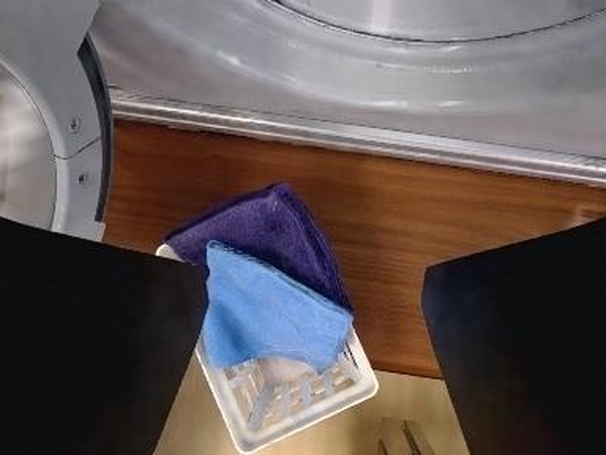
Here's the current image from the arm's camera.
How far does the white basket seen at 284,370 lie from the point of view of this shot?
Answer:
34.7cm
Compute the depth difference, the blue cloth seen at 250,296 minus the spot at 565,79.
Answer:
5.6cm
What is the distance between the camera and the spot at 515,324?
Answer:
5.9cm
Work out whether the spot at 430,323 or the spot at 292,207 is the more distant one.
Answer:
The spot at 292,207
